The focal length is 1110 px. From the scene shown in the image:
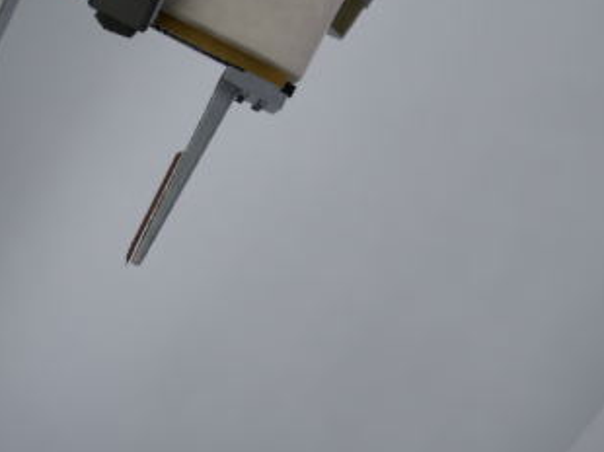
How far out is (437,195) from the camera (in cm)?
144.7

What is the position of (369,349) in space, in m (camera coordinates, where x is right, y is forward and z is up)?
(0.084, 1.415, -0.156)

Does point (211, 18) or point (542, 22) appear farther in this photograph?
point (542, 22)

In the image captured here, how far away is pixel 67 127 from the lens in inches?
80.59

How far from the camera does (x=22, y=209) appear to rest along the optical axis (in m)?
2.038

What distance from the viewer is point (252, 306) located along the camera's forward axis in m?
1.571

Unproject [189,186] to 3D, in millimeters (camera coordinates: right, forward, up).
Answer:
(-177, 1760, 63)

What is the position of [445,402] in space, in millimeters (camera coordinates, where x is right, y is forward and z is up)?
(167, 1317, -206)

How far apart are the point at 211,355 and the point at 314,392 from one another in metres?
0.206

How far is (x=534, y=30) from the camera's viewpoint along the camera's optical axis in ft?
4.779

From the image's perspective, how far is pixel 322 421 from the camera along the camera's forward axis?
1.415m

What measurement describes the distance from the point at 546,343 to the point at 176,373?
57.6cm

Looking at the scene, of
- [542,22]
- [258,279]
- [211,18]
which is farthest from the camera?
[258,279]

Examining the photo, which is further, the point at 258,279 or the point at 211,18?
the point at 258,279

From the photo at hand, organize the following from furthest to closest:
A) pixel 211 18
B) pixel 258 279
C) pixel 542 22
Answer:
1. pixel 258 279
2. pixel 542 22
3. pixel 211 18

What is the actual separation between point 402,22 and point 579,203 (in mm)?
429

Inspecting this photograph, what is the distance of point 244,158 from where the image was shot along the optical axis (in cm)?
170.4

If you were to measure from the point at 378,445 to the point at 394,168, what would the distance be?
377mm

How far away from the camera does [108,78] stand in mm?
2022

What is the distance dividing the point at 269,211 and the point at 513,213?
15.52 inches

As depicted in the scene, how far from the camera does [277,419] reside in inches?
57.54

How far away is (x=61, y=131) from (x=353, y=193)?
74.3cm
